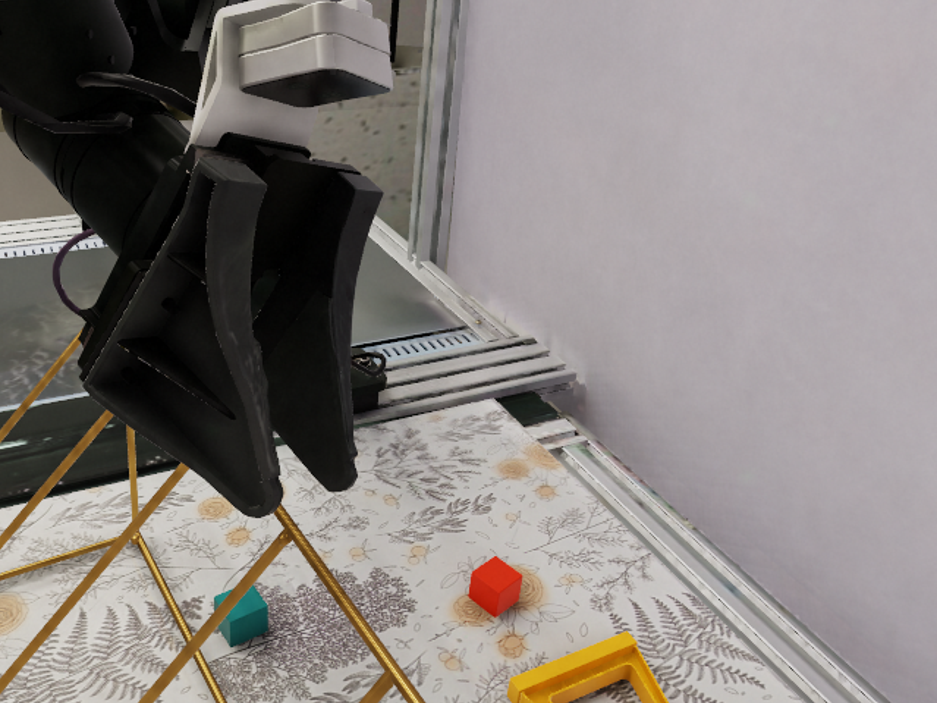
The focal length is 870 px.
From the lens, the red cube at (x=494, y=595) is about 24 inches away.
